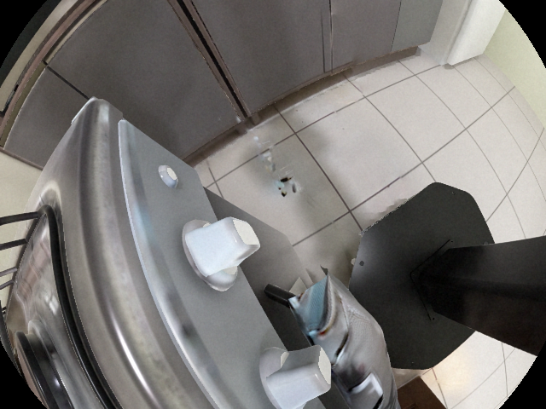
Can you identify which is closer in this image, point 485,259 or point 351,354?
point 351,354

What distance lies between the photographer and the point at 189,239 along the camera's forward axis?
0.255 ft

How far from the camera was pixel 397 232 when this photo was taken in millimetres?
501

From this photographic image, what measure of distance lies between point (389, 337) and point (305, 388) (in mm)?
573

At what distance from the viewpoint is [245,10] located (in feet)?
1.29

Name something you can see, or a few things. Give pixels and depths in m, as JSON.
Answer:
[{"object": "black wire grate", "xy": [62, 288], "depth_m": 0.046}, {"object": "dish towel", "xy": [351, 341], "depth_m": 0.149}, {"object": "stove knob", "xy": [217, 239], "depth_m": 0.077}, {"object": "igniter button", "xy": [171, 178], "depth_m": 0.102}]

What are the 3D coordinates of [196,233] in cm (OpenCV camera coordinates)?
(-3.0, 1.2, 7.9)

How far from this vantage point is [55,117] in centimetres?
32.7

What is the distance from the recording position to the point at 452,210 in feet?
1.55

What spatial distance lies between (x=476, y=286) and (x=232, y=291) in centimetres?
39.5

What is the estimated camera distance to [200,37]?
43.4cm

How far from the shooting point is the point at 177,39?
0.39 metres

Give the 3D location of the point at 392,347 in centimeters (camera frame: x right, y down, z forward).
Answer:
(33.3, 40.0, 42.6)

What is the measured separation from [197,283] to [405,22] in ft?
3.91

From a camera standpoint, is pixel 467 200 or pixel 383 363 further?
pixel 467 200

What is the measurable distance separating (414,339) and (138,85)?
3.498 ft

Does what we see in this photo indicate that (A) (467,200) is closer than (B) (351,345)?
No

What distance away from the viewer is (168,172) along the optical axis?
0.332 feet
